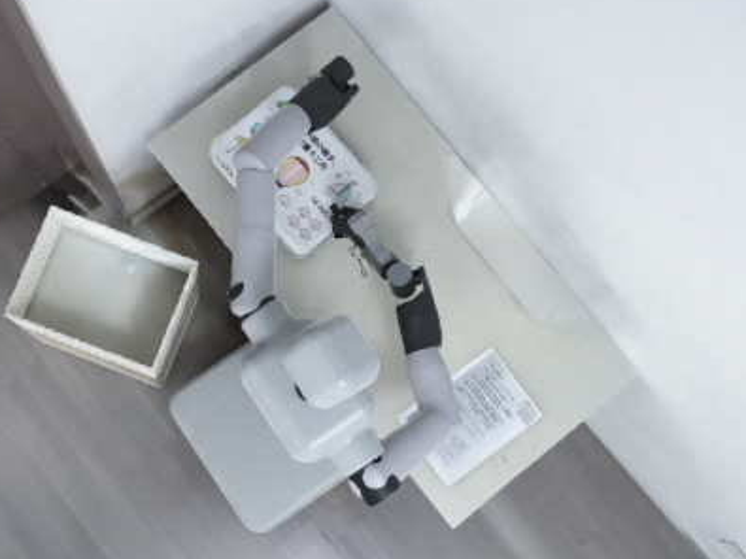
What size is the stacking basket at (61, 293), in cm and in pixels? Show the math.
Real span ≈ 41.4 cm
Opposite edges: (26, 261), (179, 320)
Span in pixels = sqrt((179 - 26)^2 + (320 - 261)^2) = 164 px
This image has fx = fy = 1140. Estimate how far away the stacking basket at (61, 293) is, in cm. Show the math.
Distance = focal length * real span / span in pixels = 1140 * 41.4 / 164 = 287.8 cm
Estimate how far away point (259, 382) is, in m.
2.271
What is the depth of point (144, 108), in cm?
273.2
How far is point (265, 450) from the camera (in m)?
3.247
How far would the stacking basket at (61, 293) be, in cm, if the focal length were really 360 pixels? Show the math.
Distance = focal length * real span / span in pixels = 360 * 41.4 / 164 = 90.9 cm
